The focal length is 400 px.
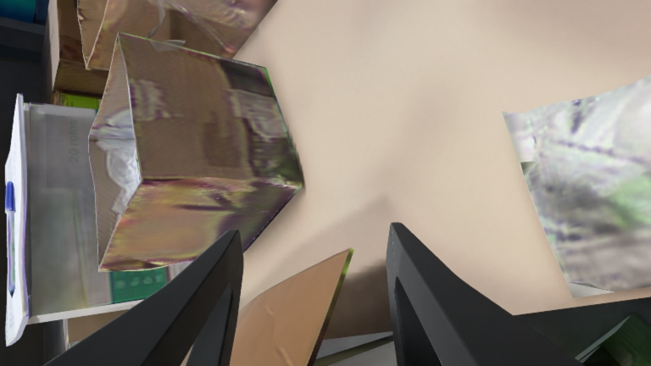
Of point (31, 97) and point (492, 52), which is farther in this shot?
point (31, 97)

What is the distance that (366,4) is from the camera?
15.18 inches

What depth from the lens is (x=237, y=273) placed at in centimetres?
11.0

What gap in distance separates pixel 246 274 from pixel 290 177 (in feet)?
0.60

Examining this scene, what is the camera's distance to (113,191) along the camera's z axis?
512 mm

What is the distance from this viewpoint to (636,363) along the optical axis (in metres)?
0.69

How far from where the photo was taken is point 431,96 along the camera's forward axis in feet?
1.07

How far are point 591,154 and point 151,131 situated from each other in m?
0.34

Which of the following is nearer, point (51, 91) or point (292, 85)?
point (292, 85)

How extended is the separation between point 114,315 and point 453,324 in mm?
783

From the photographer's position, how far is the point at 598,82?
23.9 cm

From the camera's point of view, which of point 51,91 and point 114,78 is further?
point 51,91

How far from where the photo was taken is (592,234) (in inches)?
9.02

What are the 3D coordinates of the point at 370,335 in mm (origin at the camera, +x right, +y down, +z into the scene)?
(116, 389, 1032)

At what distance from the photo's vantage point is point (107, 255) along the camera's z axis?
433 mm

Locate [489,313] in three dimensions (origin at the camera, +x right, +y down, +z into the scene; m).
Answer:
(0.027, 0.021, 0.066)

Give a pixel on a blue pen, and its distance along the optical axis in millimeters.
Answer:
(9,193), 530 millimeters

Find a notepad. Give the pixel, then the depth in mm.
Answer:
(15,167), 548 mm

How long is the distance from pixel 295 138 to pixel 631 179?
1.066 feet
